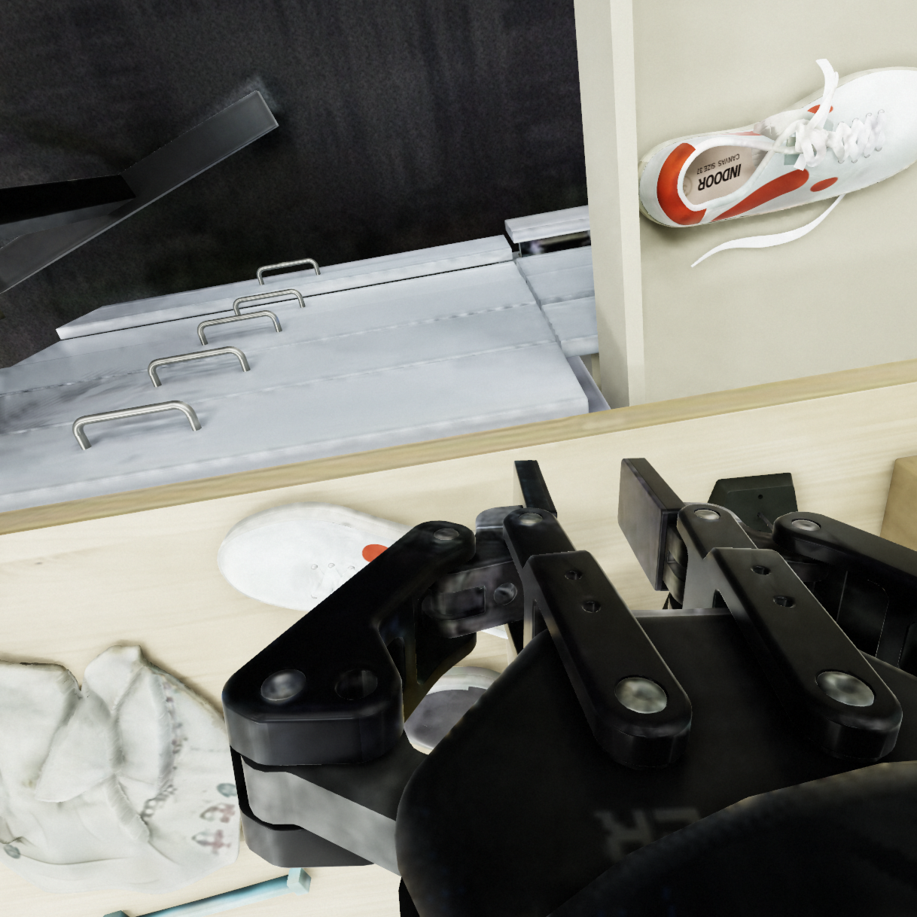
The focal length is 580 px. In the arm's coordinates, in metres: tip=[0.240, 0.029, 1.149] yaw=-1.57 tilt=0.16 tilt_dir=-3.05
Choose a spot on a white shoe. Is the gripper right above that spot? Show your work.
White shoe: pixel (760, 177)
Going straight down, the gripper lands at: (467, 191)
Offset right in the image ≈ 0.193 m
Offset up in the image ≈ 0.068 m
Image right, in the arm's axes = (cos(yaw), sin(yaw)) = (cos(-1.57), sin(-1.57)) = (0.001, -1.000)
Image up, in the arm's axes = (-sin(yaw), cos(yaw)) = (1.000, 0.001)
Move = offset right × image right + offset up × image up = 0.193 × (0.001, -1.000) + 0.068 × (1.000, 0.001) = (0.068, -0.193) m
Target = tip + move = (0.240, 0.029) + (0.068, -0.193) = (0.308, -0.164) m
Length of the move = √(0.068² + (-0.193)²) = 0.205 m
Lined up (within 0.02 m)? 0.205 ≥ 0.02, so no
